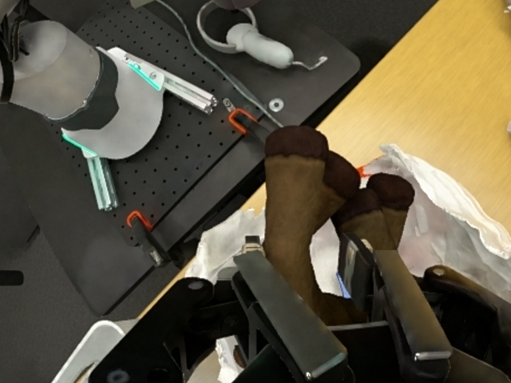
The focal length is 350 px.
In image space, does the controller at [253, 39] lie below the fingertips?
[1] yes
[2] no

2

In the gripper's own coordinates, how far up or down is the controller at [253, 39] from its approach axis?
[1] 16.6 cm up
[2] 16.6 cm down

1

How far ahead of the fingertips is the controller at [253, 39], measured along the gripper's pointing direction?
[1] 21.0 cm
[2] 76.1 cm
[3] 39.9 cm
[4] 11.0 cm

3

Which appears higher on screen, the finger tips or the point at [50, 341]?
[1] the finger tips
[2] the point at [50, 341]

1

